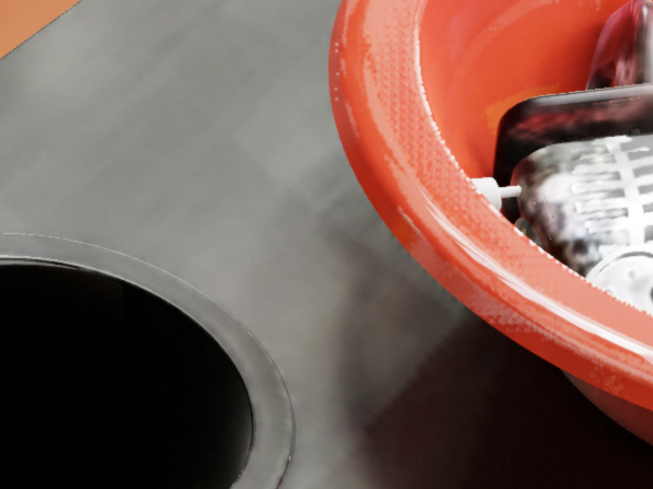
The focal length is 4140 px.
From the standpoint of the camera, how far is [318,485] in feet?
2.253

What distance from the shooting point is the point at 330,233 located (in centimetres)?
74.0

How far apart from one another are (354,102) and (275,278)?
0.161 feet

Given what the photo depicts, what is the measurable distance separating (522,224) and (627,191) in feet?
0.066

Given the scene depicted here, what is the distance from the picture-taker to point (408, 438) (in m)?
0.700

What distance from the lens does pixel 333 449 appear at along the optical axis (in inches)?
27.34

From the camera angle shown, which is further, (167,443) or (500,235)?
(167,443)

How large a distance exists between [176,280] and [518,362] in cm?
6.1

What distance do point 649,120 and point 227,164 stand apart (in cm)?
8.0

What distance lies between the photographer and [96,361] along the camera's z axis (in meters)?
0.731

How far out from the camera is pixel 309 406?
2.303 feet

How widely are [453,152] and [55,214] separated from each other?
73 millimetres

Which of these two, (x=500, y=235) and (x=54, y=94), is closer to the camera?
(x=500, y=235)

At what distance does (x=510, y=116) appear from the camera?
722mm

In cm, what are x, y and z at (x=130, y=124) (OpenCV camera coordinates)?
(-3.6, -2.2, 75.6)

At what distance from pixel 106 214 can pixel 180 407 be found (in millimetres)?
37

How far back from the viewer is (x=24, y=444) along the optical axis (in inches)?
29.43

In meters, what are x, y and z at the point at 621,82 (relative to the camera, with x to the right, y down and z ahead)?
(0.053, -0.029, 0.744)

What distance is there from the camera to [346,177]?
2.474ft

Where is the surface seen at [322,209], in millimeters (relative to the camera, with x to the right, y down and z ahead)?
(-1, -6, 745)
